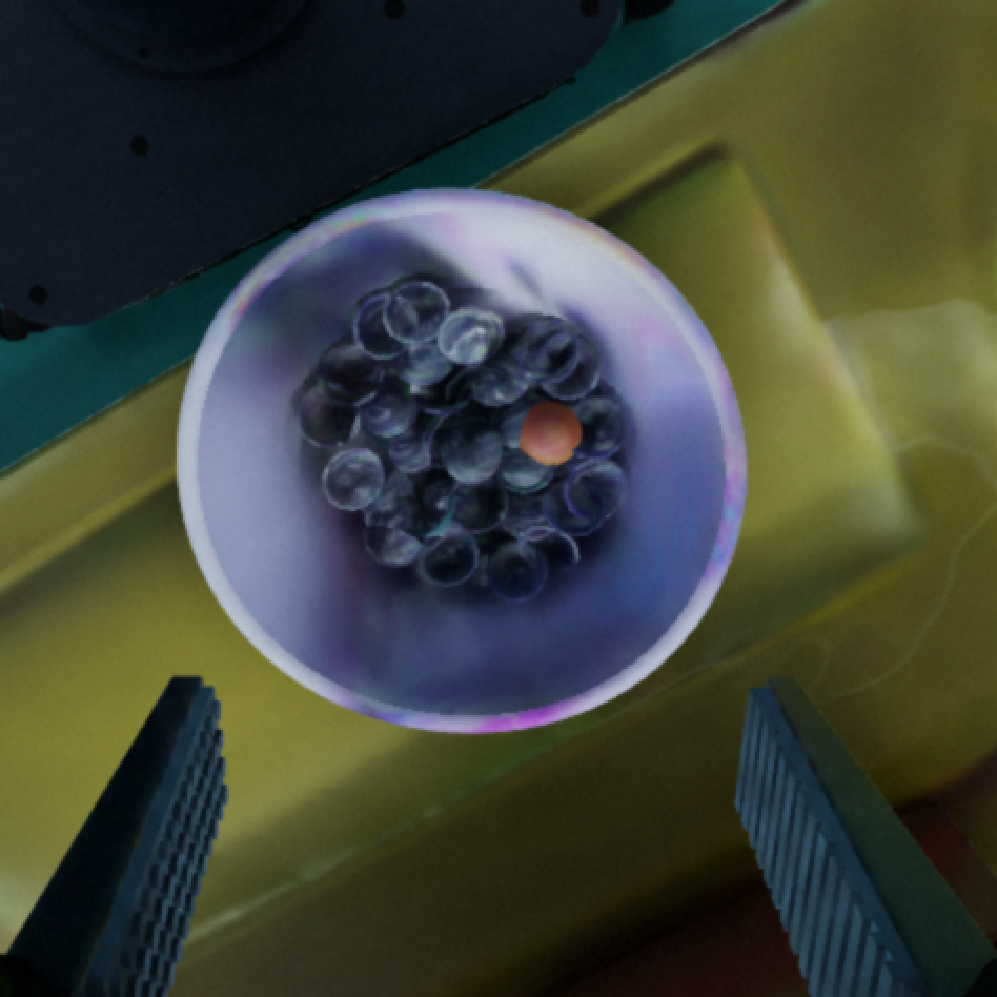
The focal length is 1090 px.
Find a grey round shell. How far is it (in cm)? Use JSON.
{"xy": [472, 327], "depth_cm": 26.3}
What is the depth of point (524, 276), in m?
0.247
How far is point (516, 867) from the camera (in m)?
0.324
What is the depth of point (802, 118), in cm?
26.4
